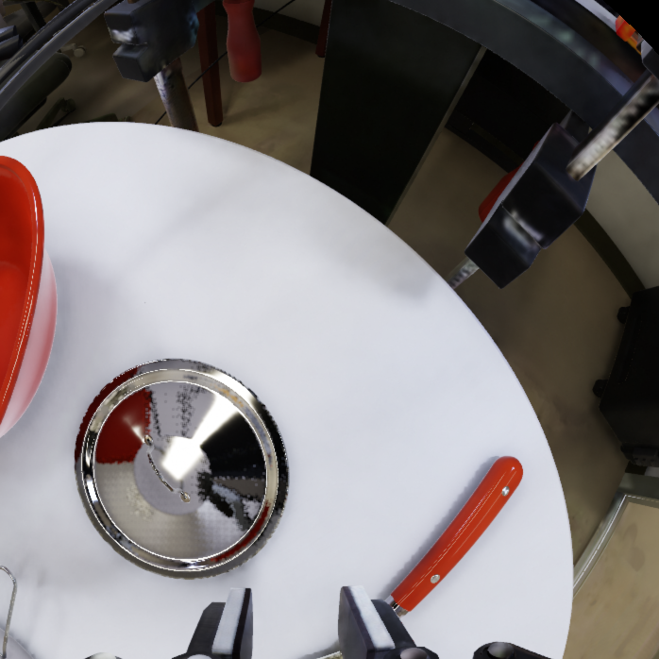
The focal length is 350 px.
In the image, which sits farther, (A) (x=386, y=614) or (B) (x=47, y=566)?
(B) (x=47, y=566)

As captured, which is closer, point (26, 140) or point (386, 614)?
point (386, 614)

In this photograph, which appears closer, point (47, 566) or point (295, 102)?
point (47, 566)

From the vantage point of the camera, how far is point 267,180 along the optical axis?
0.166 metres

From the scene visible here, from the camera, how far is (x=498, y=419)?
6.06 inches

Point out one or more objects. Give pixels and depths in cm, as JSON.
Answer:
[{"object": "fork", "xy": [482, 504], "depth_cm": 13.1}, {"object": "silver lid", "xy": [171, 481], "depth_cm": 12.2}]

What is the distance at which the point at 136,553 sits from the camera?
0.112 meters

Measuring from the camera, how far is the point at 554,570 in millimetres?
140

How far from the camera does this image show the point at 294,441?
138 millimetres

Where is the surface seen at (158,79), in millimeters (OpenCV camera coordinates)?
(-91, -153, 152)

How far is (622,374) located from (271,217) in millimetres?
1313

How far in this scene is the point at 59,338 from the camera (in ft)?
0.433

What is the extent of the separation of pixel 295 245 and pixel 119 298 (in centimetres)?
8.6

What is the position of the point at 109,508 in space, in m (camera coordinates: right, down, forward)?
(-0.097, 0.077, 0.117)

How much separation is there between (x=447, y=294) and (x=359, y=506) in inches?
4.20

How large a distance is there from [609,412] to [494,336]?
1.657 ft

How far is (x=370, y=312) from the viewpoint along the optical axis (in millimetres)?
156

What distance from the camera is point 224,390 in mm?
136
